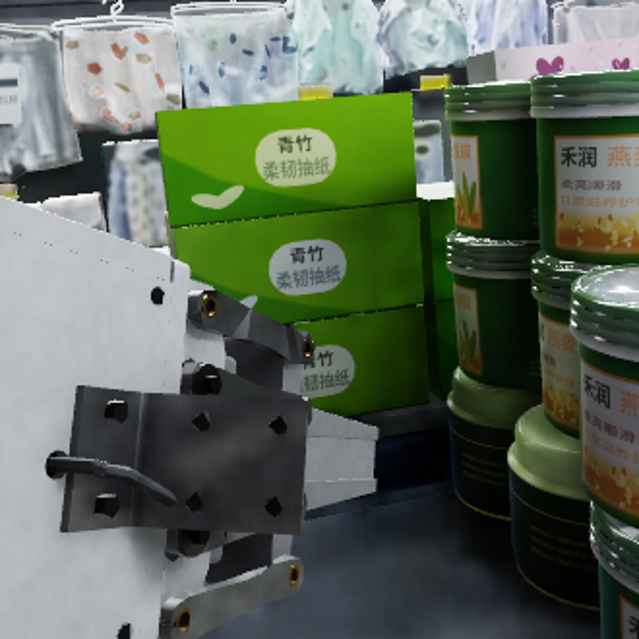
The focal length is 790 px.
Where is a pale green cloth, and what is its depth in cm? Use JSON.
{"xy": [324, 30], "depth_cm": 184.8}
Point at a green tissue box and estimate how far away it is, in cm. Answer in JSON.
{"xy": [353, 144], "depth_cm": 58.8}
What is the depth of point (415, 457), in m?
0.580
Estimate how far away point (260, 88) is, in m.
1.869
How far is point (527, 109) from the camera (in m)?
0.447
